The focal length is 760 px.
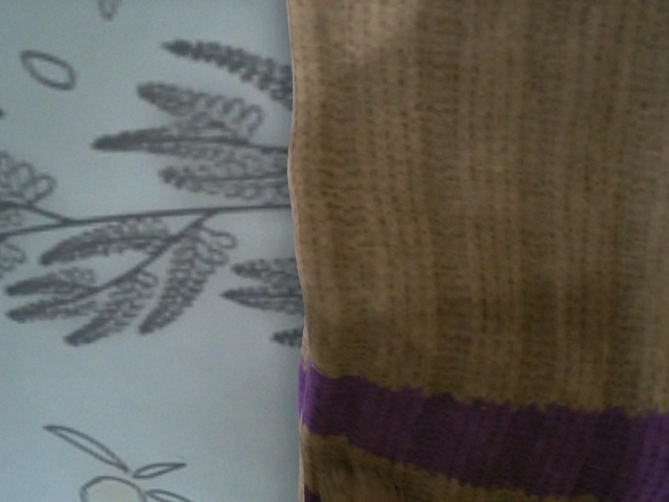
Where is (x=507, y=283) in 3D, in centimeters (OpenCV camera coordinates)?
(1.6, 0.3, 7.0)

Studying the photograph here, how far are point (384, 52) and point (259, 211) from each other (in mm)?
25

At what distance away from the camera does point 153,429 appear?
98mm

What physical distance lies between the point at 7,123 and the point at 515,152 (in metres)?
0.053

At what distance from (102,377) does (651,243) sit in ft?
0.216

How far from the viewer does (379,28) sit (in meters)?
0.067

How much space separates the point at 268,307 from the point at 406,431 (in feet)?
0.074

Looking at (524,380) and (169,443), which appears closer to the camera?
(524,380)

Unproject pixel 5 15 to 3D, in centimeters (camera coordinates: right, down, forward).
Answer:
(-3.3, -2.4, 7.7)

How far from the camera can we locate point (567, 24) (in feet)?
0.208

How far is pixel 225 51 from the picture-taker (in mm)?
77

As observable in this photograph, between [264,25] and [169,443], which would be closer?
[264,25]

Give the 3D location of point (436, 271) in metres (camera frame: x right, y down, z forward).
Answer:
(0.009, 0.002, 0.070)

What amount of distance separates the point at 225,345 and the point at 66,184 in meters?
0.026

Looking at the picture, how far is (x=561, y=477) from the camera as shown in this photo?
0.077 m

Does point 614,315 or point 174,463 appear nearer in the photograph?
point 614,315

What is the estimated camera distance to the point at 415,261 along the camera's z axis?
0.069 meters

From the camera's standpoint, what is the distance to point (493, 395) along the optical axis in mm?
72

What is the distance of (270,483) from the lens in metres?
0.101

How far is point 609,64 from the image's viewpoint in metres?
0.064

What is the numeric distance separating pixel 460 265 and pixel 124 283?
4.1 centimetres
